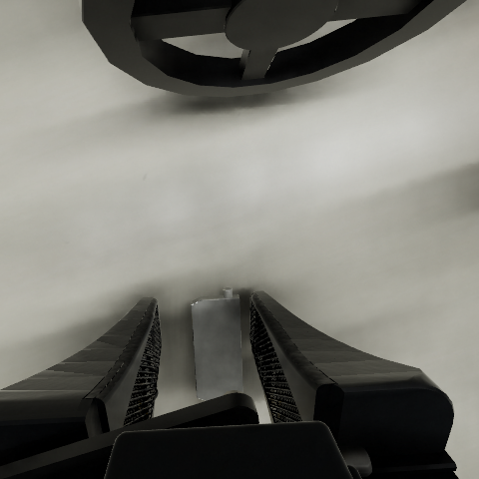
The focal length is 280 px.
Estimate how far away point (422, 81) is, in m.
0.119
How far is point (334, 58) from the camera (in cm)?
8.3
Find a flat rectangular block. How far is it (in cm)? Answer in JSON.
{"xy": [225, 376], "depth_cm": 12.8}
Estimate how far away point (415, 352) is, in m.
0.135
